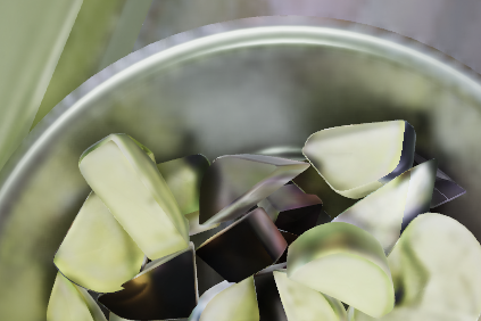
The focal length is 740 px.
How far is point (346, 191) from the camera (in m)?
0.32
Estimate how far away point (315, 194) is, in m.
0.33
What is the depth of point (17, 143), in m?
0.31
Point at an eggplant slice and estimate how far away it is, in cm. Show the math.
Location: (138, 182)
Opposite edges: (98, 141), (183, 249)
Size in pixels = √((183 − 98)² + (249 − 141)²) = 137 px
Actual size ≈ 5.5 cm
Distance = focal length × actual size / size in pixels = 740 × 5.5 / 137 = 29.7 cm
